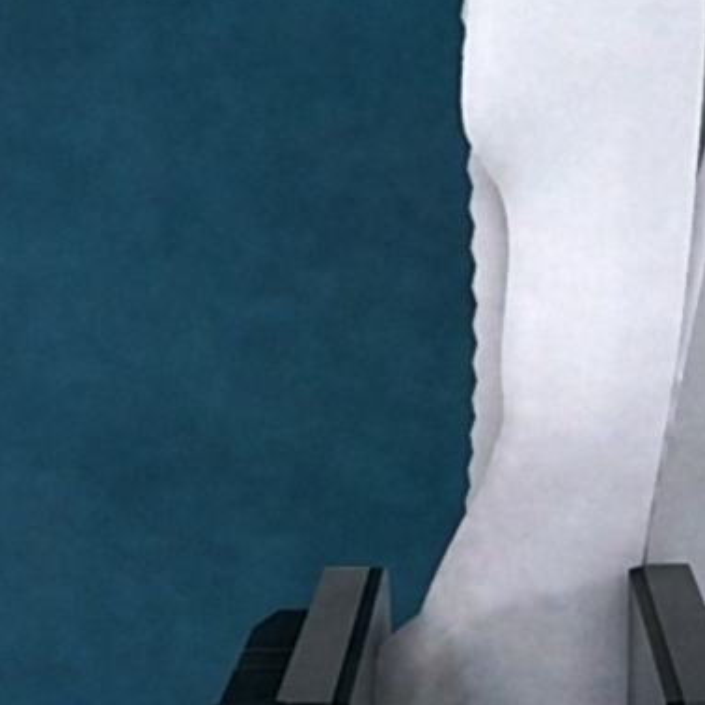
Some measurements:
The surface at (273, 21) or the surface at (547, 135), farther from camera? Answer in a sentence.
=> Out of the surface at (273, 21) and the surface at (547, 135), the one further from the camera is the surface at (273, 21).
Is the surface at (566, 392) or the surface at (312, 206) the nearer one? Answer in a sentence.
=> Of the surface at (566, 392) and the surface at (312, 206), nearest the camera position is the surface at (566, 392).
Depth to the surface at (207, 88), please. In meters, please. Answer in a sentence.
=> Judging by eye, the surface at (207, 88) is 0.357 metres from the camera.
